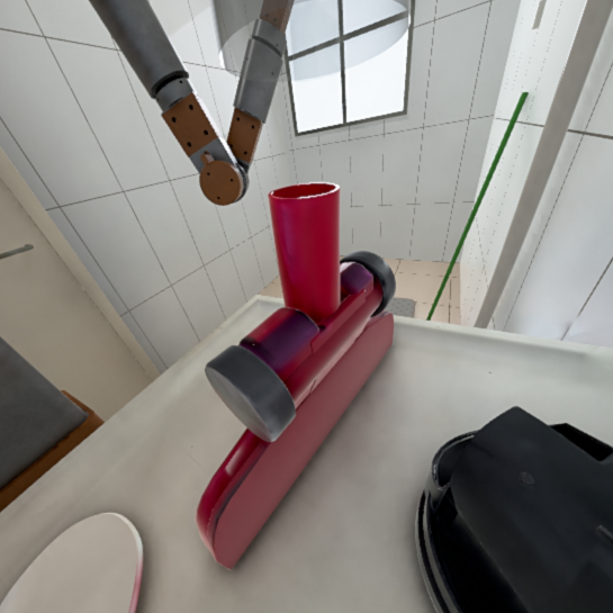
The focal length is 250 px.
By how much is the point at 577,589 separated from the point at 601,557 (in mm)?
14

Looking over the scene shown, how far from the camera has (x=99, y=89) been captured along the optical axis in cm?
115.3

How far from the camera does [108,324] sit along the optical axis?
1.294m

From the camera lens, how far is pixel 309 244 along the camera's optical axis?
118mm

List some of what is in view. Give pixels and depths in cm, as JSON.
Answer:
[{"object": "long thin green rod", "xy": [474, 212], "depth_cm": 123.0}]

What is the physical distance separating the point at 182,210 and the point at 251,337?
182.3 centimetres

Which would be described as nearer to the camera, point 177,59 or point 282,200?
point 282,200

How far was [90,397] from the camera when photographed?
1260 mm

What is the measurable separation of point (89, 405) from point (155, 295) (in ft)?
2.254

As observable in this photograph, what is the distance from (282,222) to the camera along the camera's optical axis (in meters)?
0.116

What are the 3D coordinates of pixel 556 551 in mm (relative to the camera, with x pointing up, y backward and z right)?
(-86, -88, 87)

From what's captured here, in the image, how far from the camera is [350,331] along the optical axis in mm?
162

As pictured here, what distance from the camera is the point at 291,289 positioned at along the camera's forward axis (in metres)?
0.137

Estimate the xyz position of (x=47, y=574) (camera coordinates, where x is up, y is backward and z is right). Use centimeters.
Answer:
(-17.2, -14.9, -16.7)

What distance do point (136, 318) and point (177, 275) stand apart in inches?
15.00

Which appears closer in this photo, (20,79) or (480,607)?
(480,607)

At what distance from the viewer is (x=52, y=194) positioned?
3.446 ft

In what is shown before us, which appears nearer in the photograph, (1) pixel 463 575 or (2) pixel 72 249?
(1) pixel 463 575
